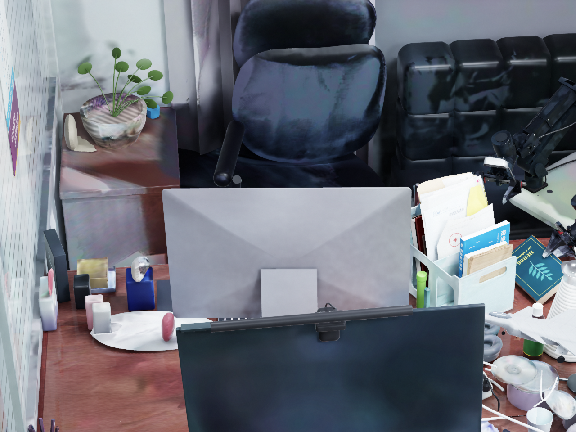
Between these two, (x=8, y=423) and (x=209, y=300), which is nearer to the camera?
(x=8, y=423)

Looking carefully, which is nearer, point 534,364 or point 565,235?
point 534,364

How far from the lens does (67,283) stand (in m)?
4.515

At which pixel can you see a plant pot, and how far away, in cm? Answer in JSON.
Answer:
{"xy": [99, 112], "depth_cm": 552.1}

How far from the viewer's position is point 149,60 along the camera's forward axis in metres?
5.512

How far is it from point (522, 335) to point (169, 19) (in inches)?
81.38

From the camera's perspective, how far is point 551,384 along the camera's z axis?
160.99 inches

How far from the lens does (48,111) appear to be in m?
5.359

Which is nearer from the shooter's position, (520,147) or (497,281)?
(497,281)

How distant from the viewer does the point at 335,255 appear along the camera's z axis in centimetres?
416.7

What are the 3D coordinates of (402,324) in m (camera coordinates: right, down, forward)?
(0.263, 0.251, 3.602)

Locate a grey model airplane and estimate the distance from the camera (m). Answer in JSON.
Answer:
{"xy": [561, 337], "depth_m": 4.027}

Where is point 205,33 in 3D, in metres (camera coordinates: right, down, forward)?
(-0.291, -0.645, 5.501)

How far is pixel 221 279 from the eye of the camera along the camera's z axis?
422.7cm

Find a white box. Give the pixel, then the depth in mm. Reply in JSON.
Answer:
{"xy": [100, 313], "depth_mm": 4344}

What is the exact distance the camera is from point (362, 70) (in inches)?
213.65

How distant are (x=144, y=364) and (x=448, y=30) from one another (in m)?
1.998

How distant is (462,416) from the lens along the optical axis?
3.796m

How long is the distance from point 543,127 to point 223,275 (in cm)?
123.8

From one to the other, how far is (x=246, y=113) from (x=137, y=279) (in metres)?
1.226
